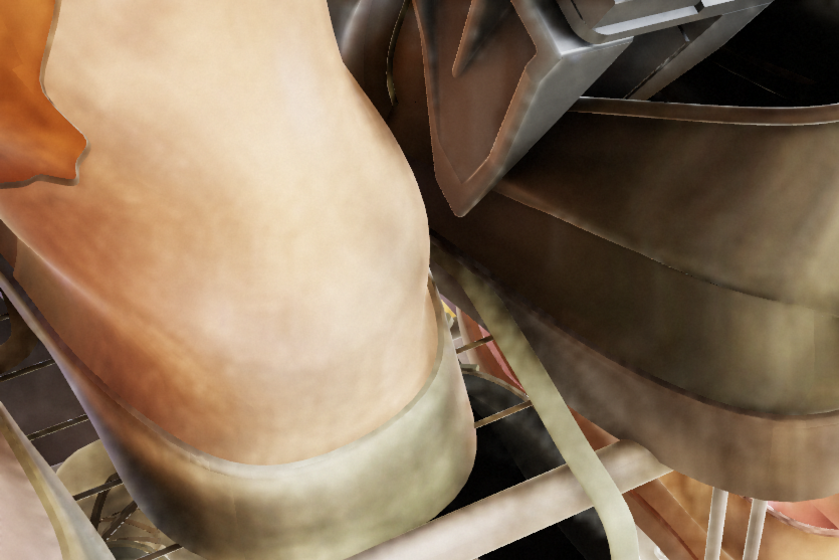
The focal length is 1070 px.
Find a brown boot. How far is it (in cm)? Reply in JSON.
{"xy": [235, 359], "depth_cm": 19.9}
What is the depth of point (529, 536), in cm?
45.6
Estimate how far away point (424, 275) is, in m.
0.214
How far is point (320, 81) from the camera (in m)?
0.181
